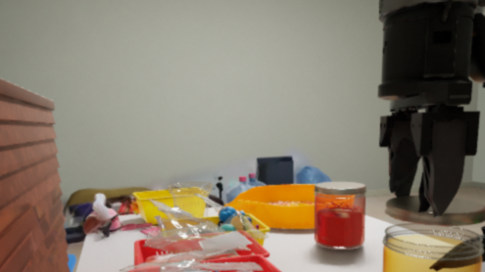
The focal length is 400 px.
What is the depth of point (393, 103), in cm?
39.6
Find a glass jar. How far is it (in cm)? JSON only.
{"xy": [334, 221], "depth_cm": 64.5}
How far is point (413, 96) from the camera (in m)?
0.332
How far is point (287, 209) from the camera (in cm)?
78.5
